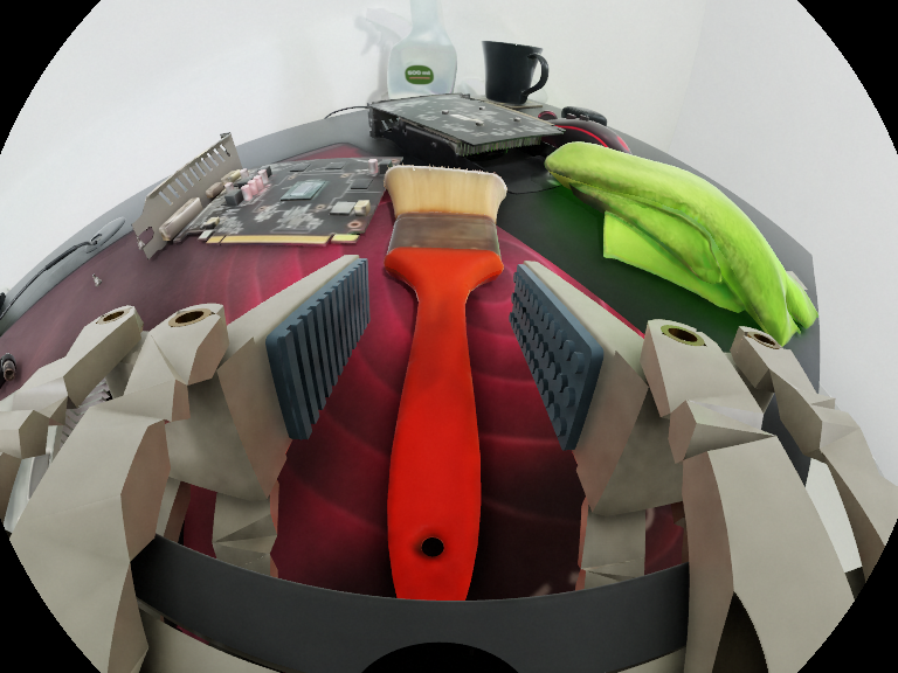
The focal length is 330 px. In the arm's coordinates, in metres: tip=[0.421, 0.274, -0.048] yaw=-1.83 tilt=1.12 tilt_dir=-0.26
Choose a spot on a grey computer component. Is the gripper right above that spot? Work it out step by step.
Grey computer component: at (236, 208)
Going straight down, the gripper lands at: (438, 330)
Offset right in the image ~ -0.141 m
Offset up in the image ~ 0.109 m
Image right, in the arm's axes = (cos(yaw), sin(yaw)) = (cos(-1.83), sin(-1.83)) = (-0.256, -0.967)
Image up, in the arm's axes = (-sin(yaw), cos(yaw)) = (0.967, -0.256)
Move = offset right * image right + offset up * image up = -0.141 * (-0.256, -0.967) + 0.109 * (0.967, -0.256) = (0.141, 0.108) m
Goal = tip + move = (0.421, 0.274) + (0.141, 0.108) = (0.562, 0.382) m
Length of the move = sqrt(0.141**2 + 0.108**2) = 0.178 m
Lined up (within 0.02 m)? 0.178 >= 0.02, so no
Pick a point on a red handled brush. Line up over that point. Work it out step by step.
Red handled brush: at (439, 222)
Going straight down, the gripper lands at: (438, 330)
Offset right in the image ~ -0.001 m
Offset up in the image ~ 0.064 m
Image right, in the arm's axes = (cos(yaw), sin(yaw)) = (cos(-1.83), sin(-1.83)) = (-0.256, -0.967)
Image up, in the arm's axes = (-sin(yaw), cos(yaw)) = (0.967, -0.256)
Move = offset right * image right + offset up * image up = -0.001 * (-0.256, -0.967) + 0.064 * (0.967, -0.256) = (0.062, -0.015) m
Goal = tip + move = (0.421, 0.274) + (0.062, -0.015) = (0.483, 0.259) m
Length of the move = sqrt(0.062**2 + (-0.015)**2) = 0.064 m
Lined up before moving (within 0.02 m)? 0.064 >= 0.02, so no
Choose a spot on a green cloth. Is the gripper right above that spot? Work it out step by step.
Green cloth: at (681, 244)
Going straight down, the gripper lands at: (438, 330)
Offset right in the image ~ 0.135 m
Offset up in the image ~ 0.069 m
Image right, in the arm's axes = (cos(yaw), sin(yaw)) = (cos(-1.83), sin(-1.83)) = (-0.256, -0.967)
Image up, in the arm's axes = (-sin(yaw), cos(yaw)) = (0.967, -0.256)
Move = offset right * image right + offset up * image up = 0.135 * (-0.256, -0.967) + 0.069 * (0.967, -0.256) = (0.032, -0.148) m
Goal = tip + move = (0.421, 0.274) + (0.032, -0.148) = (0.453, 0.126) m
Length of the move = sqrt(0.032**2 + (-0.148)**2) = 0.151 m
Lined up (within 0.02 m)? 0.151 >= 0.02, so no
